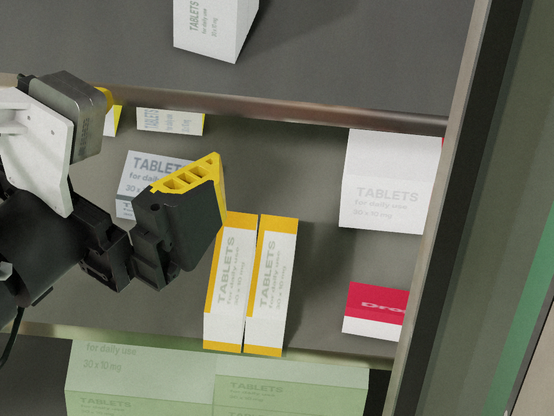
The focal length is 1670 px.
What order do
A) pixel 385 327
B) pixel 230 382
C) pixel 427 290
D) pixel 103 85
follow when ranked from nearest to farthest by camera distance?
pixel 427 290, pixel 103 85, pixel 385 327, pixel 230 382

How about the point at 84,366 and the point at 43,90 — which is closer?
the point at 43,90

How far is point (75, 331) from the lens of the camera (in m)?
1.472

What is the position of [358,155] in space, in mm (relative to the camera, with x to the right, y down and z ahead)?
(72, -46, 1474)

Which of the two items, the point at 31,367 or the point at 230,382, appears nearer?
the point at 230,382

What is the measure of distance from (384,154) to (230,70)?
0.328m

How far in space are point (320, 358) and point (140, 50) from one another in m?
0.403

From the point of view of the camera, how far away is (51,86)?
0.941 meters

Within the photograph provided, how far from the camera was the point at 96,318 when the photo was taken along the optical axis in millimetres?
1469

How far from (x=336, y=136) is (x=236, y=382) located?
0.253 metres

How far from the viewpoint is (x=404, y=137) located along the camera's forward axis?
148.8 cm

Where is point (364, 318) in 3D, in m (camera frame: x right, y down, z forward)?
(0.076, 0.096, 1.446)

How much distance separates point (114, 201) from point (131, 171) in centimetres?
3.6

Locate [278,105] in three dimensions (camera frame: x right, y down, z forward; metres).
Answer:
(0.001, -0.072, 1.172)

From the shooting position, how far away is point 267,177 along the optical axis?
1.560 metres

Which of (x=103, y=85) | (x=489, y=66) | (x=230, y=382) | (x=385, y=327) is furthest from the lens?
(x=230, y=382)

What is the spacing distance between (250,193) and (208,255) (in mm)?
78

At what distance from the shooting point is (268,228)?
1.453m

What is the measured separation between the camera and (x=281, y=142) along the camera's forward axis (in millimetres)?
1584

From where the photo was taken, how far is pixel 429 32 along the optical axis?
1.207 metres

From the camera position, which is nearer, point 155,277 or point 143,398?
point 155,277

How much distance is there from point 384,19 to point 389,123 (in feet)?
0.275

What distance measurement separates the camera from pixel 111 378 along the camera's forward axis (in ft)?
5.257
